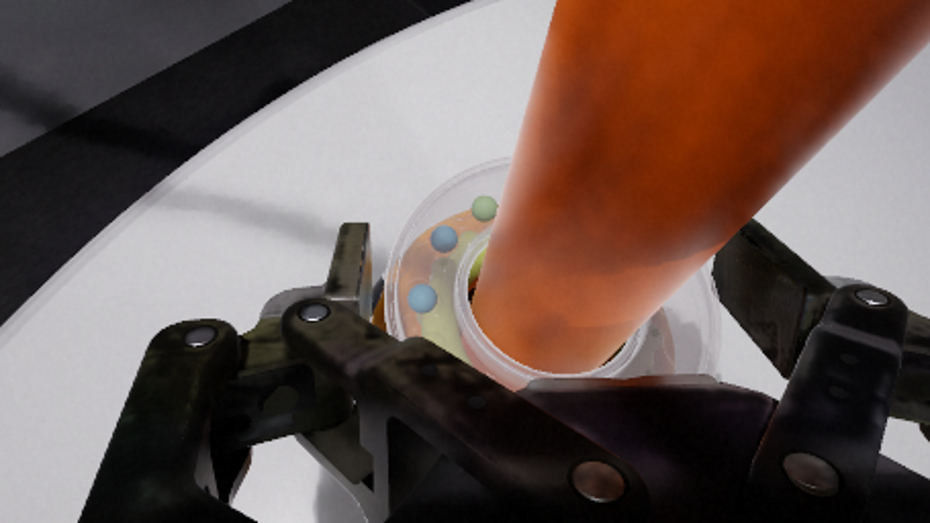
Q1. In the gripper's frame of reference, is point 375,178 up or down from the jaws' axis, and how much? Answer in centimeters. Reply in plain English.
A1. For the arm to point straight at point 375,178, its up/down shift in the gripper frame is 2.0 cm down.

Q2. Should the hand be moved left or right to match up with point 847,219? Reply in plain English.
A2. Right, judging by the image.

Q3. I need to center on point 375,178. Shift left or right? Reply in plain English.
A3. Point 375,178? left.

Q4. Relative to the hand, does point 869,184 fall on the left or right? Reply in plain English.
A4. Confirmed: right.

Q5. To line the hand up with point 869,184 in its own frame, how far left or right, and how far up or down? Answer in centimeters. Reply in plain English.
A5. To line the gripper up with point 869,184 in its own frame, it should move 15.9 cm to the right and 2.5 cm down.

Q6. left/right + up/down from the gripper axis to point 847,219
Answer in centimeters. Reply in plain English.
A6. Go 14.3 cm to the right and 3.4 cm down.

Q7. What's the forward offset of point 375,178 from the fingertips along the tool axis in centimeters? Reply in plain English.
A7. 9.2 cm more.

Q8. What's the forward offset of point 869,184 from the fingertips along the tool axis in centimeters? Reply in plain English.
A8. Approximately 8.8 cm.

